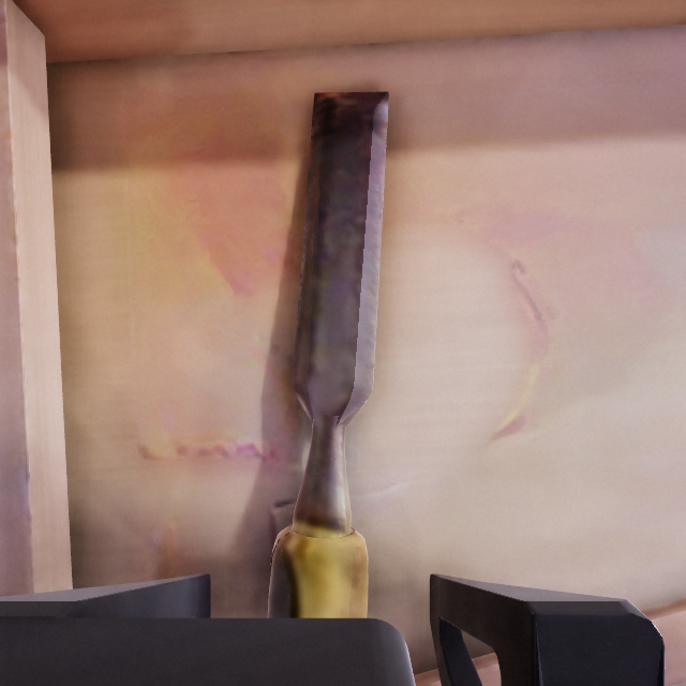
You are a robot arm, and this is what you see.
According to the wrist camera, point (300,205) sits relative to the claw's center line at 11.7 centimeters up.
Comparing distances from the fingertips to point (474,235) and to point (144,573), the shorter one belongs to point (144,573).
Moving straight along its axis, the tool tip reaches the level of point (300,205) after 1.0 centimeters.
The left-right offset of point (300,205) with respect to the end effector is 0.6 centimeters to the left.
